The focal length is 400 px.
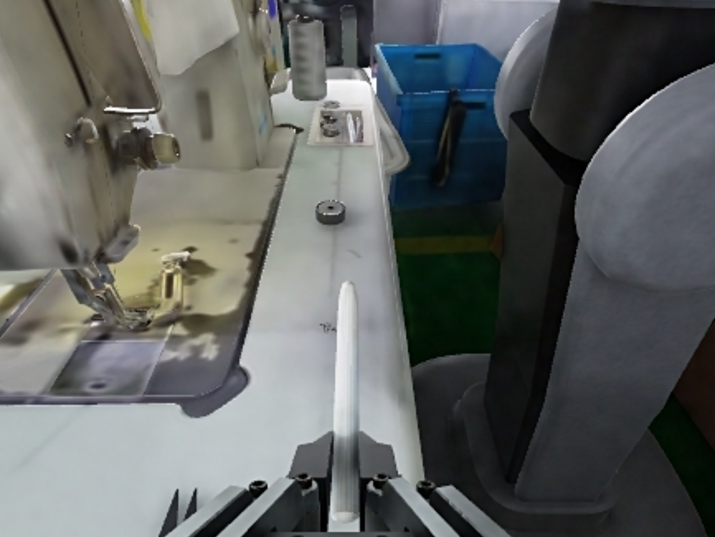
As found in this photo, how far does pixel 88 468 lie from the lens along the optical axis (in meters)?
0.216

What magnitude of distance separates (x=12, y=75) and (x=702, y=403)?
54.85 inches

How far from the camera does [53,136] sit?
7.37 inches

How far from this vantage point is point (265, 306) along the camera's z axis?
0.323 m

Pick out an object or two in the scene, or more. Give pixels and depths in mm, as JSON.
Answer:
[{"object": "cream sewing machine", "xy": [162, 4], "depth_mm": 287}, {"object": "parts tray", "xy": [342, 109], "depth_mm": 695}, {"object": "sewing machine slide plate", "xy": [134, 370], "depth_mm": 270}, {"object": "thread cone", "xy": [312, 48], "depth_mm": 685}]

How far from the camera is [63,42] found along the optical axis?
0.658 ft

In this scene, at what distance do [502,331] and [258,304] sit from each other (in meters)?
0.362

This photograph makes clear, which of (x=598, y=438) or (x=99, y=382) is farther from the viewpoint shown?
(x=598, y=438)

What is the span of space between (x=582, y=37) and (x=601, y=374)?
28.2 centimetres

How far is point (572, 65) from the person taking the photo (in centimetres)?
30.0

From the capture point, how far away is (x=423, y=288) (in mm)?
1476

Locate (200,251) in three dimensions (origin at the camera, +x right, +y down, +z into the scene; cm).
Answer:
(-14.7, -1.1, 38.0)

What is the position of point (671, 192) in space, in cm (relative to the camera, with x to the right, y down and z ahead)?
(17.1, -3.8, 22.8)

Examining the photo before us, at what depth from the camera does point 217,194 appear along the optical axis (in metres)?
0.468

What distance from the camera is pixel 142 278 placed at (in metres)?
0.349

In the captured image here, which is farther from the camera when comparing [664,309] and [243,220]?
[243,220]

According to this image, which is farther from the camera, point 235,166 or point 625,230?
point 235,166

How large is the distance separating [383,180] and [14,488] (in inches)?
17.07
